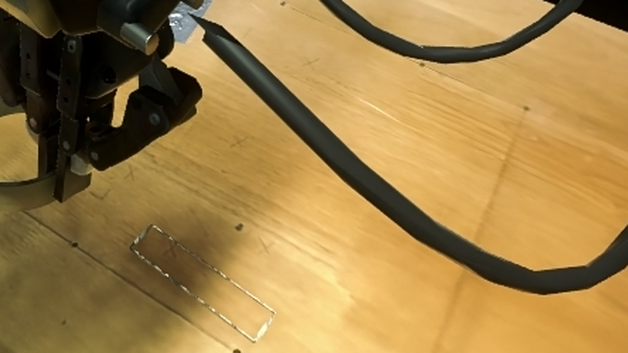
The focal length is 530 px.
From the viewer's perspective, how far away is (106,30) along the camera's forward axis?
0.325ft

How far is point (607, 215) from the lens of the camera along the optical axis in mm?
450

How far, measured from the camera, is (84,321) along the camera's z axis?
0.301 m

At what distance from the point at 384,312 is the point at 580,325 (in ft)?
0.408

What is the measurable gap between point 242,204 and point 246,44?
16.3 cm

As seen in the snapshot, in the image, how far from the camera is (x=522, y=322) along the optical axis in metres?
0.382

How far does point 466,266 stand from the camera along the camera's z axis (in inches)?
4.65

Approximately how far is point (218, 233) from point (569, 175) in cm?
27.0

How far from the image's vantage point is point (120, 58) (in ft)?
0.659

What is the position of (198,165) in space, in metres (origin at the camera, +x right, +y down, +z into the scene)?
(-0.088, -0.008, 0.386)

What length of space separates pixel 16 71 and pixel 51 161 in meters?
0.049

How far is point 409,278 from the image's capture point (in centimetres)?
37.9

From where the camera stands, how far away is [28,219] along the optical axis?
32.7cm

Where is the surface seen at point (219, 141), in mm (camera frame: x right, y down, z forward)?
(-76, -26, 403)

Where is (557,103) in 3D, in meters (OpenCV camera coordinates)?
(0.185, -0.058, 0.508)

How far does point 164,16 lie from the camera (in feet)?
0.340
